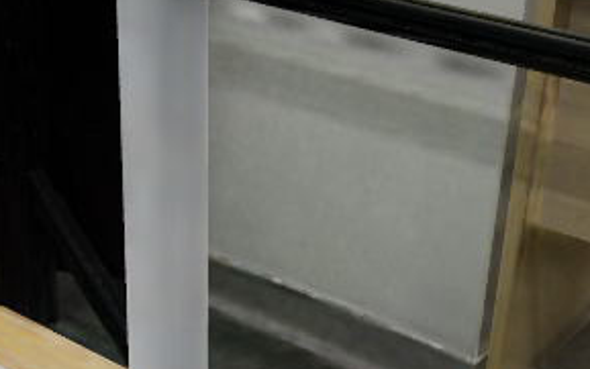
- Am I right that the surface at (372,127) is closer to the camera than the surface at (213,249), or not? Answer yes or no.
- Yes.
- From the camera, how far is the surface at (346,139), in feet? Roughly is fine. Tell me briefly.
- About 6 ft.
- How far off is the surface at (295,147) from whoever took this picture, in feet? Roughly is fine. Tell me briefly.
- Approximately 6 ft.
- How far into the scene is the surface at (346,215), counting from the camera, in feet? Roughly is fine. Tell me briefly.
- Approximately 6 ft.
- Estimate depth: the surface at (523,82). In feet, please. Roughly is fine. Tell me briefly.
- About 5 ft.
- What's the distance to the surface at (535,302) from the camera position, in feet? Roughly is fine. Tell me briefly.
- Maybe 6 ft.
